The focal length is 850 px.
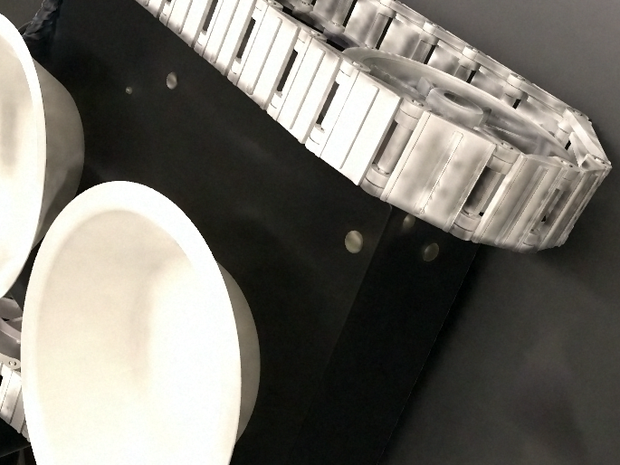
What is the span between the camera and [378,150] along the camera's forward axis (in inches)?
8.79

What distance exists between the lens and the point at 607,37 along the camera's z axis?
0.267 meters

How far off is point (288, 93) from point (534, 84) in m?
0.094

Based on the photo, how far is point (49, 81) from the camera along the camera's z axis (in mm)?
324

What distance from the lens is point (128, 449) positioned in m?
0.300

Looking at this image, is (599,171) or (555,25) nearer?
(599,171)

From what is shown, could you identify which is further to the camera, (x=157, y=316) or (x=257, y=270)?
(x=157, y=316)

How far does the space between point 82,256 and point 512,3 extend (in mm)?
170

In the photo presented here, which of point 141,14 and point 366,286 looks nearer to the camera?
point 366,286

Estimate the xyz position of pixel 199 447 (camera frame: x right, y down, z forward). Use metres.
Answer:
(-0.038, 0.075, 0.295)

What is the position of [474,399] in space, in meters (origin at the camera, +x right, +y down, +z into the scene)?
(0.058, 0.059, 0.303)

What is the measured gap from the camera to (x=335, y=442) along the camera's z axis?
0.289 metres

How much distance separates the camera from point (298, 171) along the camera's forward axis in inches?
10.58

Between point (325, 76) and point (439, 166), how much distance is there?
39 millimetres

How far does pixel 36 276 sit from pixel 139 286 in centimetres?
3.8

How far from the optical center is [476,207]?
21.5 centimetres

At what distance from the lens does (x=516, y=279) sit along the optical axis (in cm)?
29.1
